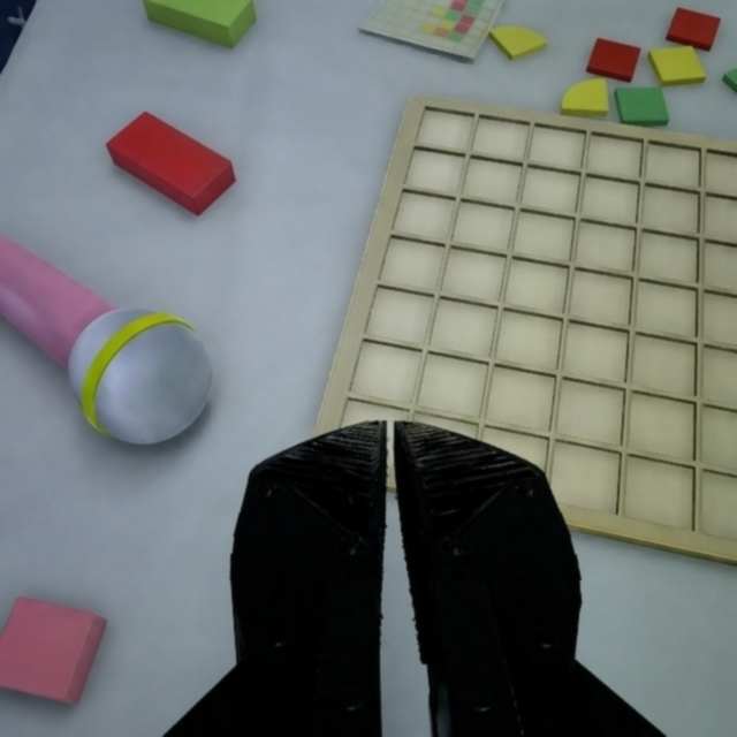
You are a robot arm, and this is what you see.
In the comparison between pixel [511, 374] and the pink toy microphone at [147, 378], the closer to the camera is the pink toy microphone at [147, 378].
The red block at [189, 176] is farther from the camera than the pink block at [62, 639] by 10 cm.
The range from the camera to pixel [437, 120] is 38 cm.
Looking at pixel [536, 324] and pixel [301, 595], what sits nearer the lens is pixel [301, 595].
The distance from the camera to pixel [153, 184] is 36 cm.
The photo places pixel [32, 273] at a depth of 30 cm.
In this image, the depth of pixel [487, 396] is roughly 30 cm.
